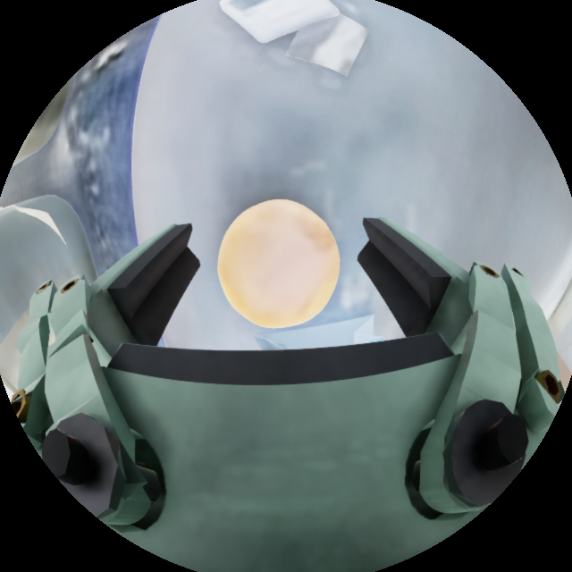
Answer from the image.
From the lens, the spot at pixel column 252, row 257 is about 5.1 in away.
Comparing the spot at pixel column 273, row 210 and the spot at pixel column 237, row 391, the more distant object is the spot at pixel column 273, row 210.
The distance from the camera to the spot at pixel column 326, row 59 comes out to 2.7 in.
Between the spot at pixel column 82, row 262 and the spot at pixel column 278, row 517, the one lying at greater depth is the spot at pixel column 82, row 262.
The distance from the camera to the spot at pixel column 321, row 291 comes out to 5.8 in.
The estimated distance from the spot at pixel column 273, row 210 to the spot at pixel column 326, row 59 is 4.3 in.
